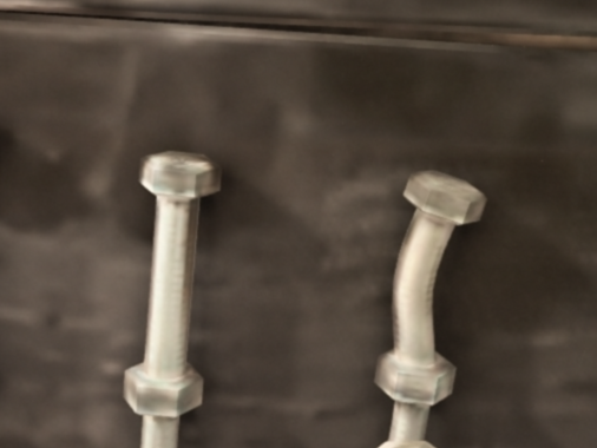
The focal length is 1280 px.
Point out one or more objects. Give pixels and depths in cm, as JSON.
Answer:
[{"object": "silver bolt", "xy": [395, 369], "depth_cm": 22.5}]

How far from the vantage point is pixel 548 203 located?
226 mm

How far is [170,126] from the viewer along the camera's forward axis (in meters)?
0.228

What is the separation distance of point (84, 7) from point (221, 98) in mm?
28

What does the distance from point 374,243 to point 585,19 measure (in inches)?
2.15

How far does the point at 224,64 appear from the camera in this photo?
224mm

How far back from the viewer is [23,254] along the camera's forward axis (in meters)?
0.237

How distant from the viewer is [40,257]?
0.236 m

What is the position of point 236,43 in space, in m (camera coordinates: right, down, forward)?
(-0.011, -0.031, 0.223)

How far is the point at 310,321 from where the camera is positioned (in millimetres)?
236

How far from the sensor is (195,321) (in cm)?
23.8

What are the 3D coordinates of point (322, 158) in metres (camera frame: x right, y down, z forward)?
(0.004, -0.012, 0.227)

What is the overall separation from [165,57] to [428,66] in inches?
1.81

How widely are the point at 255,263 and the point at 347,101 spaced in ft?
0.112

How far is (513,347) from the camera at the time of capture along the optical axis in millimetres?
235
